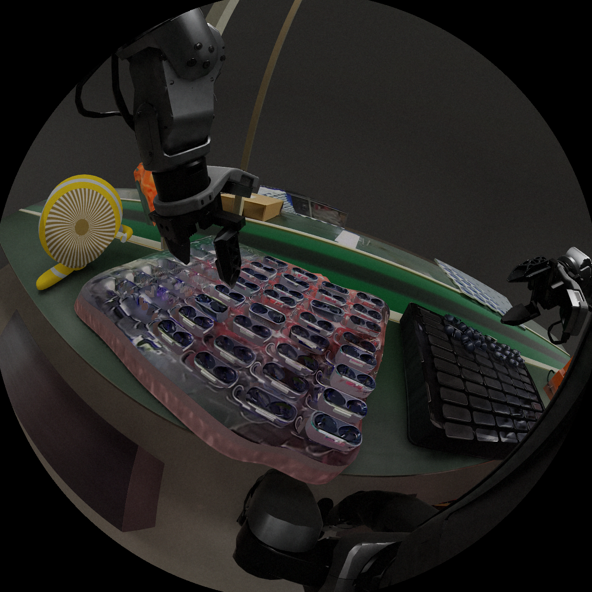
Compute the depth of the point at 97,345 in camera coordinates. The distance between the lens and the point at 97,345 is 21 cm.
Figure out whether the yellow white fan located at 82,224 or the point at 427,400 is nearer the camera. Depth-wise, of the point at 427,400 and the yellow white fan located at 82,224, the nearer is the point at 427,400.
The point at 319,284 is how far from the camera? In camera coordinates, the point at 319,284 has a depth of 42 cm.
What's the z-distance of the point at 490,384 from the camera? The point at 490,384 appears at a camera distance of 26 cm.
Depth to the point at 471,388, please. Seen from the camera, the point at 471,388 lies at a depth of 24 cm.
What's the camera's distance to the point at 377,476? In camera coordinates, the point at 377,476 has a depth of 17 cm.
